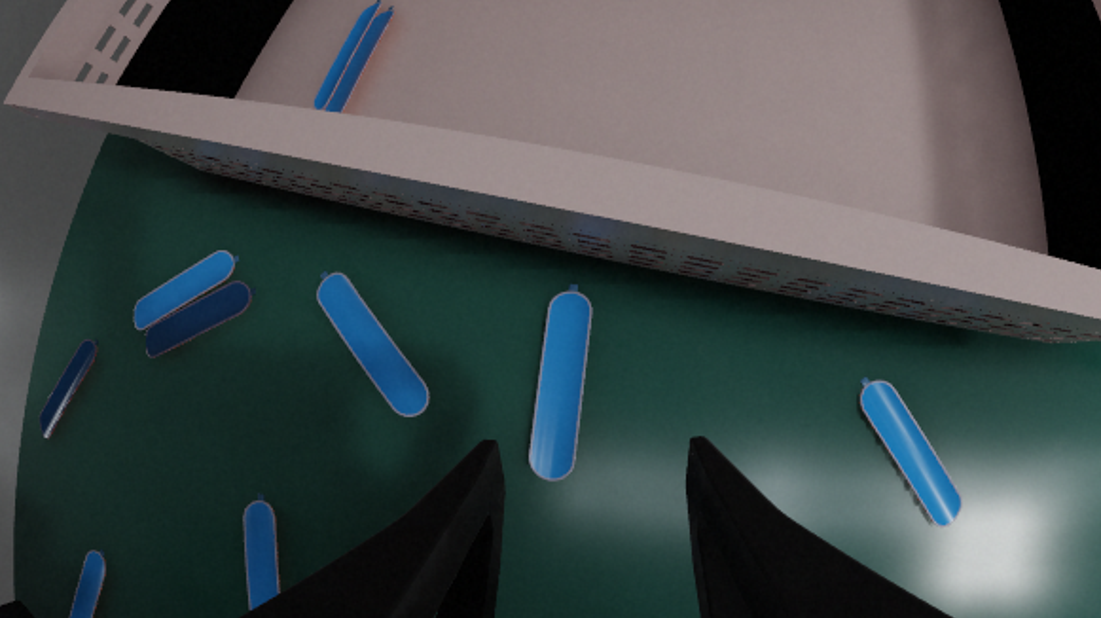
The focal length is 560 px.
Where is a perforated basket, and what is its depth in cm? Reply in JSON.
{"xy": [715, 67], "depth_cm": 21.5}
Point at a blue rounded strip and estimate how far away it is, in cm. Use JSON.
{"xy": [552, 448], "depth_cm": 16.4}
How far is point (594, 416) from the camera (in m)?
0.169
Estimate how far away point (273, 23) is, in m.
0.230
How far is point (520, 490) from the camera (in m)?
0.159
